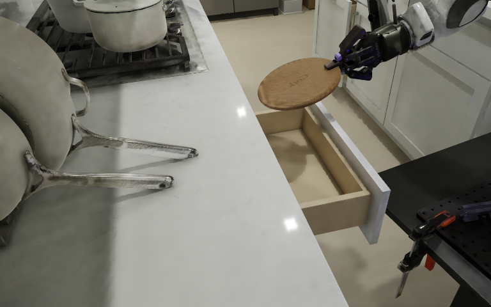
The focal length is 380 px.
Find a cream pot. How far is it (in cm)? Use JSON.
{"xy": [153, 23], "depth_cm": 99.1}
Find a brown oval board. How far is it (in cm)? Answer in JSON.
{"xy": [303, 75], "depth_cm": 85.4}
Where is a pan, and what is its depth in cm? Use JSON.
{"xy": [16, 167], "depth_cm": 51.9}
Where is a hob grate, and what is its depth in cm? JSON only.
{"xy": [126, 69], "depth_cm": 97.0}
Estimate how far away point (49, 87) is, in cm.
54.4
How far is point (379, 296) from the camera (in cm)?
150.3
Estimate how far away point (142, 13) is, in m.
0.955
